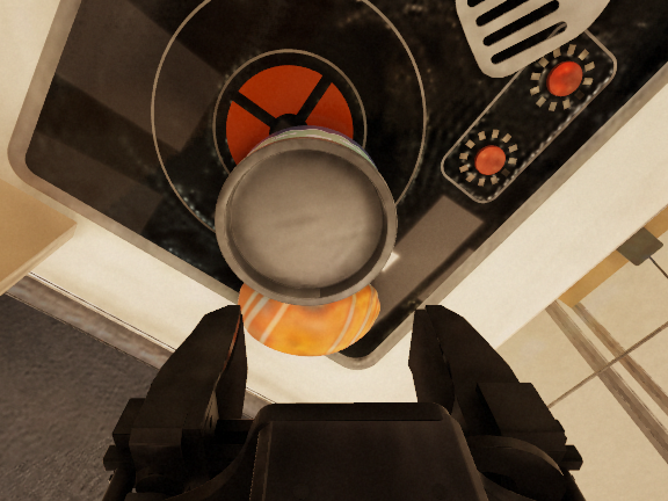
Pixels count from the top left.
Could you estimate how far the round container at pixel (321, 212) is from the camera? (in inches) A rough figure will do. Say it as you would aloud.
=> six inches
So how far is pixel (623, 478) from the round container at pixel (321, 212)? (in inches) A rough figure will do. Say it as you would aloud.
=> sixty-five inches
Give me the range from the camera to pixel (195, 449). (in inches) A rough figure will do. Say it as you would aloud.
=> three inches
Find the distance between pixel (321, 164) and the camera. (in inches) A rough figure will do. Say it as you would aloud.
=> six inches
